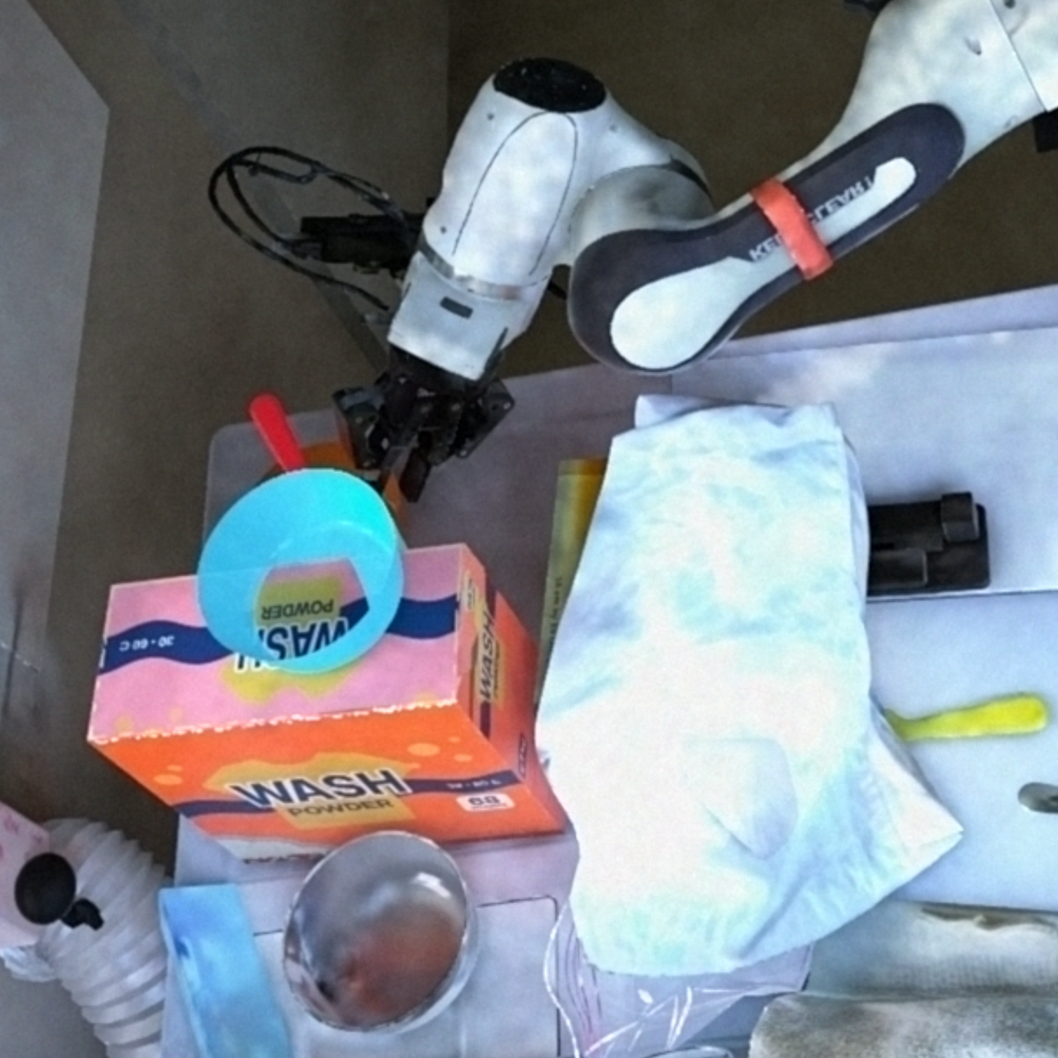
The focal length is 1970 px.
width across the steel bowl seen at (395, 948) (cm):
12.3
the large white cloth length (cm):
34.5
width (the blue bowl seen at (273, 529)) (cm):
12.0
